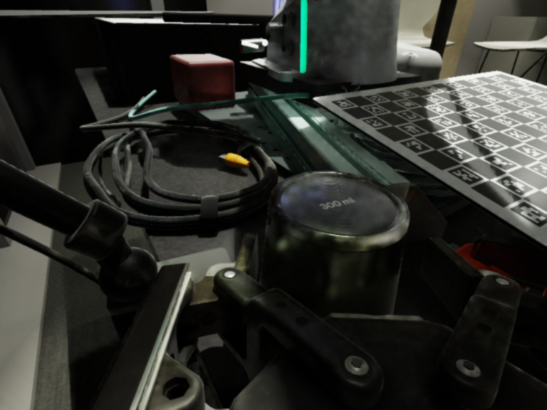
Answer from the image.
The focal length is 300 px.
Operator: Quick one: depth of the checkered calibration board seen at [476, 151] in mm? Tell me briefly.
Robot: Around 218 mm.
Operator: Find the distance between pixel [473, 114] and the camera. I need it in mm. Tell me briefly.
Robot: Its depth is about 272 mm.
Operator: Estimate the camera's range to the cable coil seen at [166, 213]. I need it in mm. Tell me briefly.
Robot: About 223 mm from the camera.
